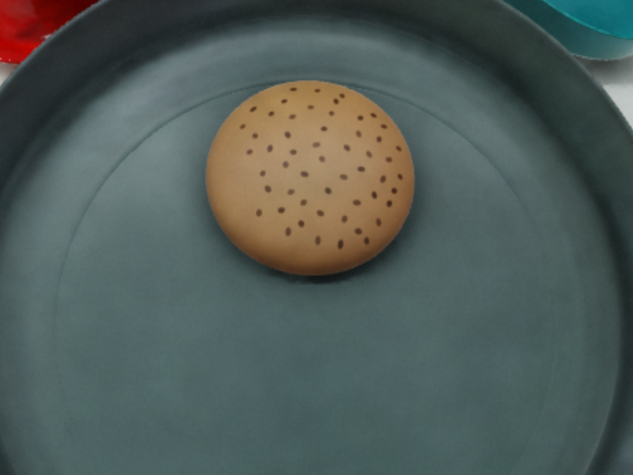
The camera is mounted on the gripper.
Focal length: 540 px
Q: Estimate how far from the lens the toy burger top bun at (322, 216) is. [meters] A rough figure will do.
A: 0.16
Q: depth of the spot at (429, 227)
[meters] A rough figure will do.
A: 0.18
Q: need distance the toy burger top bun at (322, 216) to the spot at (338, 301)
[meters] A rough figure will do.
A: 0.03
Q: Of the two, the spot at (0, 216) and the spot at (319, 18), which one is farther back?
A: spot at (319, 18)
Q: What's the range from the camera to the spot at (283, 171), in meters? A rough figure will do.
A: 0.16
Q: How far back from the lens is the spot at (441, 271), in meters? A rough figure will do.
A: 0.18
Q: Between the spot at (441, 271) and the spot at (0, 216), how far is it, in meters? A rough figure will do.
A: 0.15
